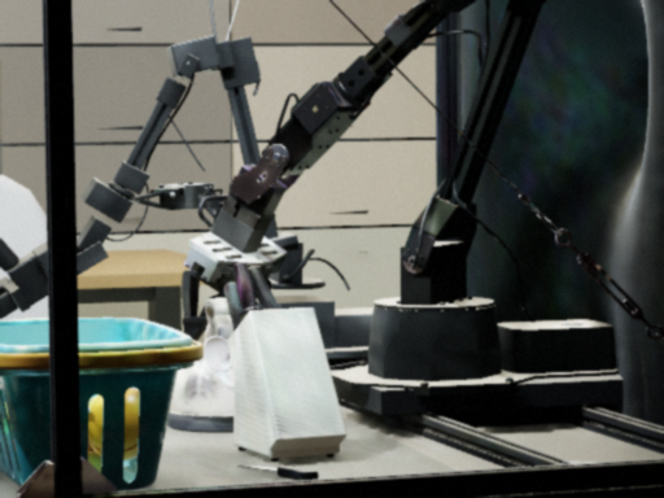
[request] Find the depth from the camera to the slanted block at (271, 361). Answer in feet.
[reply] Roughly 7.3 ft.
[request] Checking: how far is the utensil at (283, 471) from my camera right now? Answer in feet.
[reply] The camera is 6.9 ft from the utensil at (283, 471).
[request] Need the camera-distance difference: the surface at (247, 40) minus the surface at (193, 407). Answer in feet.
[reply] 1.7 ft farther.
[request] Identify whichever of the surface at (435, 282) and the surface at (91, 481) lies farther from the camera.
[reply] Looks like the surface at (435, 282).
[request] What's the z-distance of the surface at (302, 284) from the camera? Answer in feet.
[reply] The depth is 9.5 ft.
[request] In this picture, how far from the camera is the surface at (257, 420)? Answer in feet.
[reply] The camera is 7.3 ft from the surface at (257, 420).
